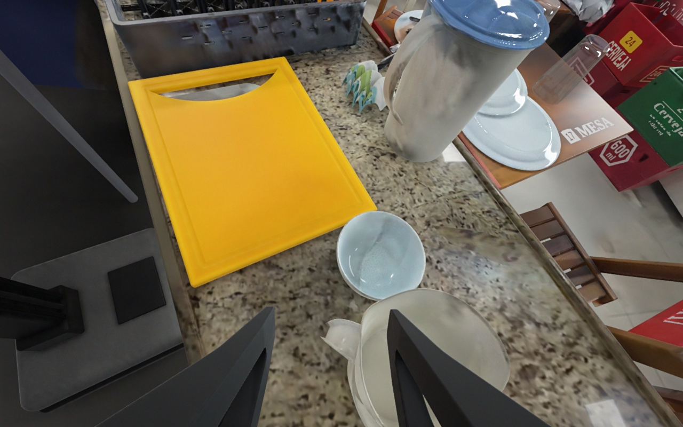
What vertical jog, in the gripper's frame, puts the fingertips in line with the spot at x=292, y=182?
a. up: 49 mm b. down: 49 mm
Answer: b
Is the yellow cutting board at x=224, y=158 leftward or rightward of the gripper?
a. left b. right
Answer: a
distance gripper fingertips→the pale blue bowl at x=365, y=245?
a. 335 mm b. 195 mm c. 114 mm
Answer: a
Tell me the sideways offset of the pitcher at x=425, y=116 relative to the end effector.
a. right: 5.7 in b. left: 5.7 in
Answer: a
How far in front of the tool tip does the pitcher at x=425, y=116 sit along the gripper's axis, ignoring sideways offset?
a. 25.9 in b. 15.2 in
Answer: b
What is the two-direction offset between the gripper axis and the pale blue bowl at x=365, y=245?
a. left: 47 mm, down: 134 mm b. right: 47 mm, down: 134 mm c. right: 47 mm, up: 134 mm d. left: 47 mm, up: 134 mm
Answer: b
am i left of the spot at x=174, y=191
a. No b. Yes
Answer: a
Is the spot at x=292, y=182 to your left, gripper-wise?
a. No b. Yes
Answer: b
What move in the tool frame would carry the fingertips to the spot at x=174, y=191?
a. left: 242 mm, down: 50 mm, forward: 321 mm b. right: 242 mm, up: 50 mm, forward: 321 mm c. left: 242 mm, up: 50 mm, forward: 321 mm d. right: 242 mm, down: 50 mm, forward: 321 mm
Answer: a
